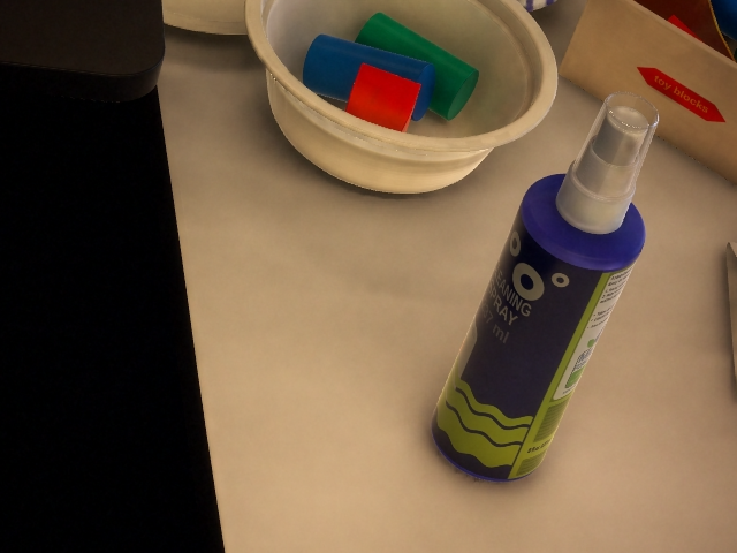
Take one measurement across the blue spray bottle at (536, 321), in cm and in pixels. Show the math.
True size: about 4.9 cm
Edge pixels: (481, 299), (594, 346)
Size in pixels = sqrt((594 - 481)^2 + (346 - 299)^2) = 122 px
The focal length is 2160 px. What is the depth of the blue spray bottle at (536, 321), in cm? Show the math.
Distance from the camera = focal length * true size / size in pixels = 2160 * 4.9 / 122 = 86.8 cm
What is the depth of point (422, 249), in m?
1.021
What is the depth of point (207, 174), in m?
1.019
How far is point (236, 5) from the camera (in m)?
1.112
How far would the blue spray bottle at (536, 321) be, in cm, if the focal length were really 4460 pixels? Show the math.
Distance from the camera = focal length * true size / size in pixels = 4460 * 4.9 / 122 = 179.1 cm
